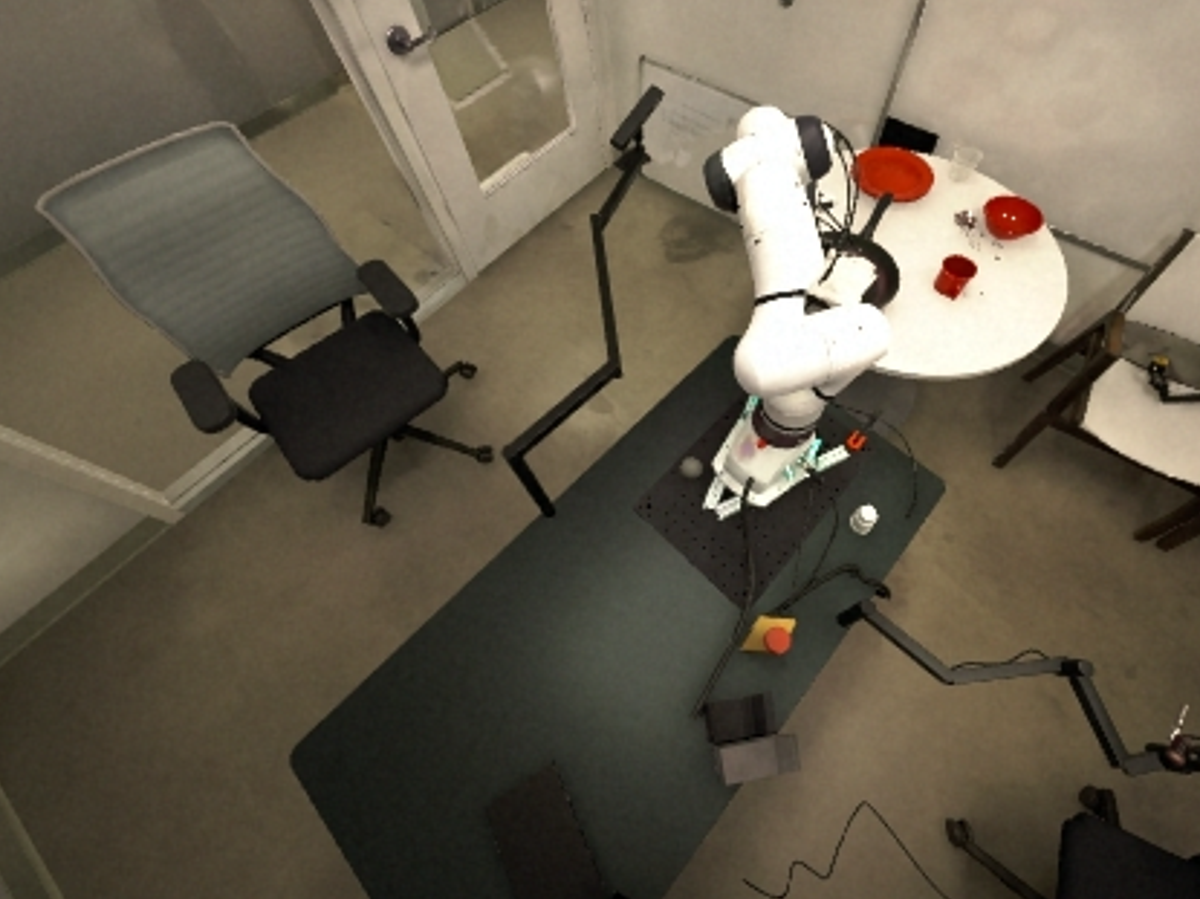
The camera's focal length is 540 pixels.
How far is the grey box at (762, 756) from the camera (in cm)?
84.3
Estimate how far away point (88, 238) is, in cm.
122.8
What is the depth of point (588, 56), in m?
2.420
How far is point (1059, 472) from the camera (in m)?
2.021
